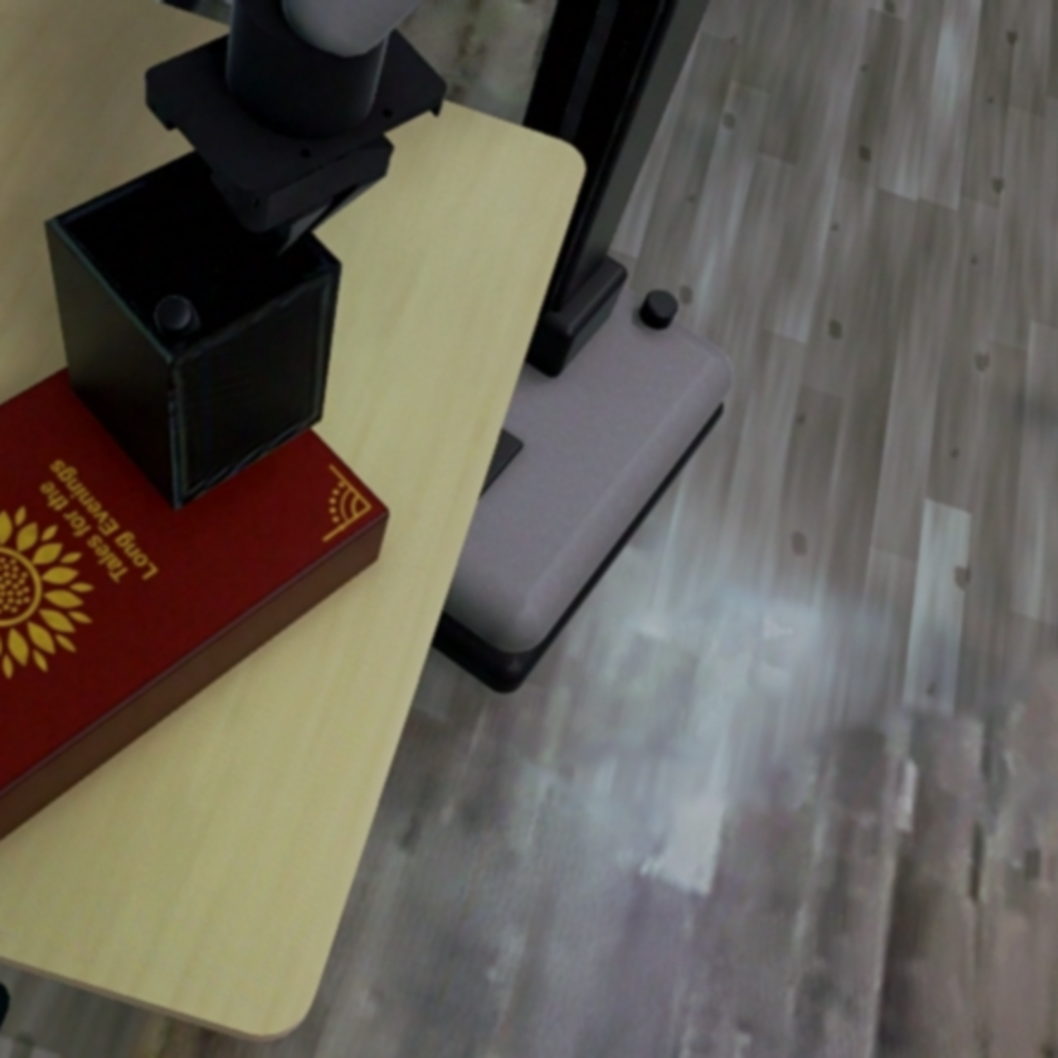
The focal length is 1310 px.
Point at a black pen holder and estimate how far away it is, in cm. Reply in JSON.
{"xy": [241, 362], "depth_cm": 56.6}
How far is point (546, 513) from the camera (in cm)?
137.7
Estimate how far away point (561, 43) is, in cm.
112.2
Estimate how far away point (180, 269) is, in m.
0.63
